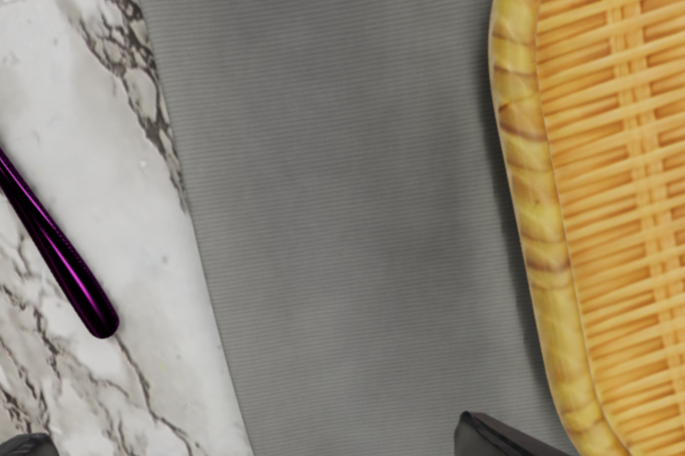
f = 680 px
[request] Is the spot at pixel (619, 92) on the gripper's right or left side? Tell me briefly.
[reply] Right for the spot at pixel (619, 92).
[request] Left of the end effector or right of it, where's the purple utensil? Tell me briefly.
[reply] My answer: left.
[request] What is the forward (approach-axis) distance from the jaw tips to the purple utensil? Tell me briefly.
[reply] Still 78mm.
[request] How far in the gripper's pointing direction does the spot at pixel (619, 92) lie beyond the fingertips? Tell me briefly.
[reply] Still 74mm.
